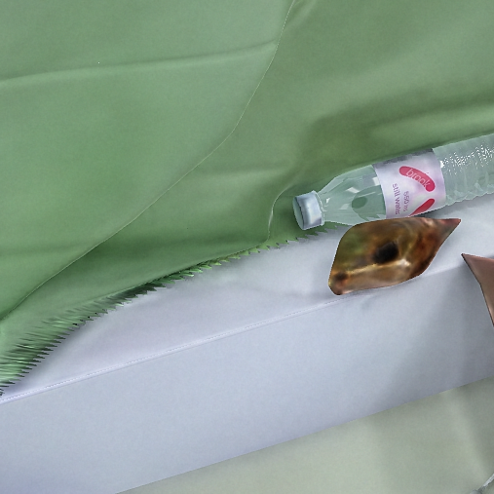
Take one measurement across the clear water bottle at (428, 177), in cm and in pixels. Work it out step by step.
Physical span ≈ 5.4 cm
Endpoints: (421, 151), (437, 208)
Span in the image = √((437 - 421)² + (208 - 151)²) = 59 px
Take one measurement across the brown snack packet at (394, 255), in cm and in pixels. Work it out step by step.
Physical span ≈ 5.9 cm
Endpoints: (388, 219), (399, 283)
Span in the image = √((399 - 388)² + (283 - 219)²) = 65 px
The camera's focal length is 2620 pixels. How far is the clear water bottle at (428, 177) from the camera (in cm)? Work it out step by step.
Depth = focal length × physical span / span in the image = 2620 × 5.4 / 59 = 239.8 cm
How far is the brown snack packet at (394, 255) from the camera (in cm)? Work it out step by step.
Depth = focal length × physical span / span in the image = 2620 × 5.9 / 65 = 237.8 cm
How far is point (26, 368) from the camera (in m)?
2.235
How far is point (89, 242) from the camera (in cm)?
220.2
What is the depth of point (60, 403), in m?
2.233
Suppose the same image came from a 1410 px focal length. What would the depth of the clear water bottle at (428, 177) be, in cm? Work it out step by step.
Depth = focal length × physical span / span in the image = 1410 × 5.4 / 59 = 129.1 cm
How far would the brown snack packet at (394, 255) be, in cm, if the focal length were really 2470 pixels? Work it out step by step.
Depth = focal length × physical span / span in the image = 2470 × 5.9 / 65 = 224.2 cm
